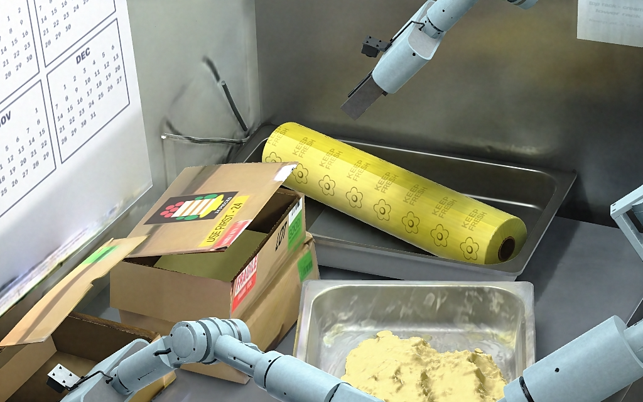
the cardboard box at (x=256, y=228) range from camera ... 3.25 metres
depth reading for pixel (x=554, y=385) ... 2.40 metres
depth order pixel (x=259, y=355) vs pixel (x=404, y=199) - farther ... Pixel (x=404, y=199)
